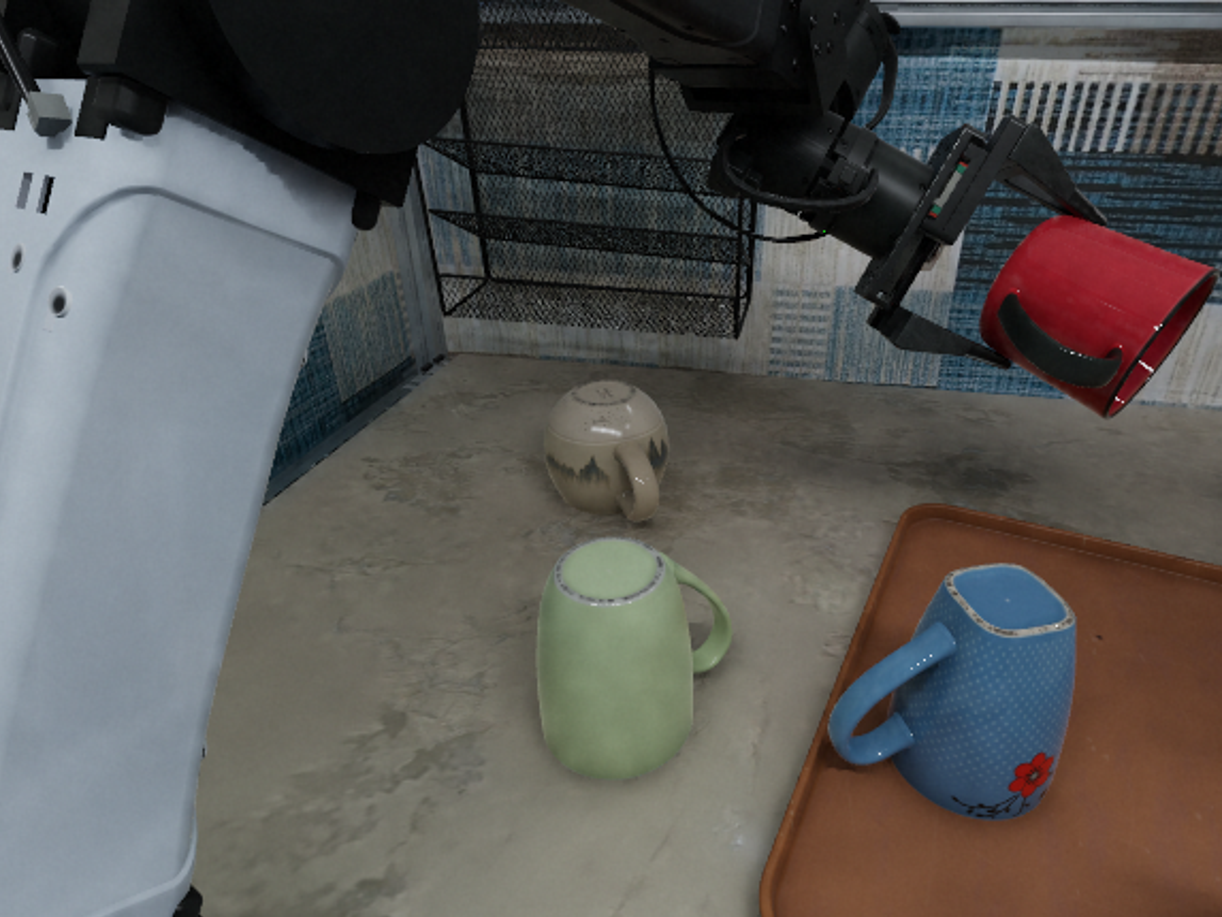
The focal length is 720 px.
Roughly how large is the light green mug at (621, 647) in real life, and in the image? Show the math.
Real size ≈ 12.2 cm
Endpoints: (567, 767), (664, 554)
Size in pixels = √((664 - 567)² + (767 - 554)²) = 234 px
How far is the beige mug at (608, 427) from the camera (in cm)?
58.8
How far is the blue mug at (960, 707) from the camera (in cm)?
35.6
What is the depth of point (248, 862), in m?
0.333
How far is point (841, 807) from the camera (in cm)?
35.6
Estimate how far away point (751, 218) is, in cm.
76.8
